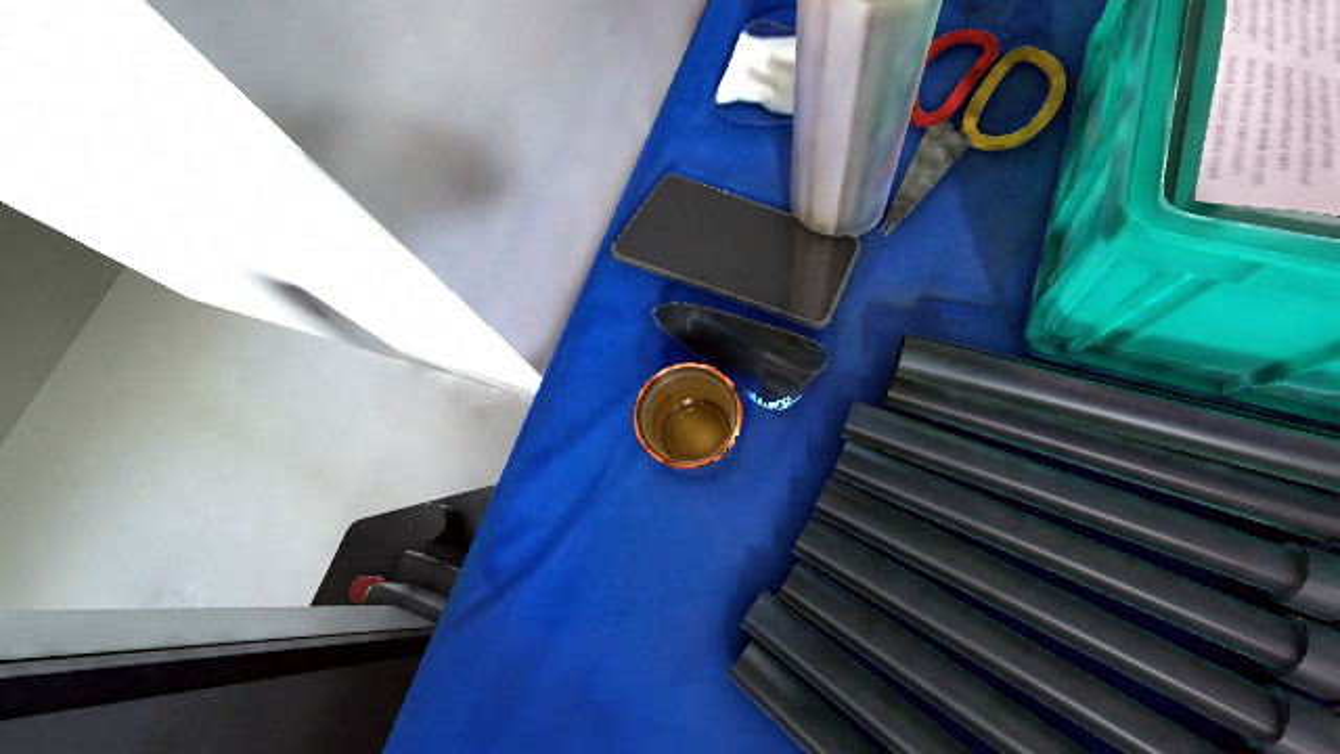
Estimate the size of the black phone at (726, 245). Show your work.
True size: about 16.5 cm
Edge pixels: (634, 213), (845, 286)
Size in pixels = sqrt((845 - 634)^2 + (286 - 213)^2) = 223 px
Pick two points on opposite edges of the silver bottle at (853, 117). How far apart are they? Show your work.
True size: about 6.4 cm
Edge pixels: (793, 115), (910, 119)
Size in pixels = sqrt((910 - 793)^2 + (119 - 115)^2) = 117 px
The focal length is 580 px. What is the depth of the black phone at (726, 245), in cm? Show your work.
Distance from the camera = focal length * true size / size in pixels = 580 * 16.5 / 223 = 42.9 cm
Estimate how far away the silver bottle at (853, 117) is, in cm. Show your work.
Distance from the camera = focal length * true size / size in pixels = 580 * 6.4 / 117 = 31.7 cm
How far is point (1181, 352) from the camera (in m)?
0.310
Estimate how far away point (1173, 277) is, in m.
0.246
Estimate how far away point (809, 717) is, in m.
0.291
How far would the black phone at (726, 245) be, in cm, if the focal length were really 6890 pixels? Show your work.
Distance from the camera = focal length * true size / size in pixels = 6890 * 16.5 / 223 = 509.8 cm
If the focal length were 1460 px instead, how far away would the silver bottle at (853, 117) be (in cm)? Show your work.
Distance from the camera = focal length * true size / size in pixels = 1460 * 6.4 / 117 = 79.9 cm
